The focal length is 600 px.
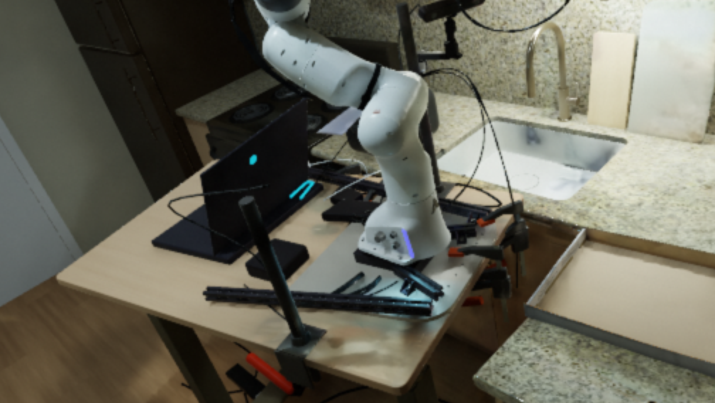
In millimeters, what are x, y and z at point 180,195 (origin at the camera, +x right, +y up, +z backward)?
(-597, 21, -2073)

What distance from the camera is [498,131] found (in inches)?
90.47

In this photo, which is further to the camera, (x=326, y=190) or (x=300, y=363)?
(x=326, y=190)

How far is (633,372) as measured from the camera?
45.45 inches

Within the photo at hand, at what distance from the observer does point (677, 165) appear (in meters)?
1.72

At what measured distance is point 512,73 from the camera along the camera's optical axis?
2253mm

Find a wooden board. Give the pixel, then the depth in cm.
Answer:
[609, 98], 195.9 cm

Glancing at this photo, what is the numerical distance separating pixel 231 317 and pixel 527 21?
4.691 feet

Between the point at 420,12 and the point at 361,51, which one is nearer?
the point at 420,12

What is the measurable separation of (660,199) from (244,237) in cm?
114.7

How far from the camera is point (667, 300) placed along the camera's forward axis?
50.69 inches

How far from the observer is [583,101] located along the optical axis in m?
2.09

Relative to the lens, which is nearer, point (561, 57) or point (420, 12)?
point (420, 12)

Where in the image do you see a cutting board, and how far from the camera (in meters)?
(675,92), 1.780 meters

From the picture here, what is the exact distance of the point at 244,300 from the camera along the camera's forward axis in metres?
1.45

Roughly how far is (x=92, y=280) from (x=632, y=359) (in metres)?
1.42

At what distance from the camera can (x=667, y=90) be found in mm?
1796

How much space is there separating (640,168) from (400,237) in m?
0.86

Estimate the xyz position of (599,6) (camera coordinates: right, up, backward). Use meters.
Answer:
(0.762, 0.614, -1.877)
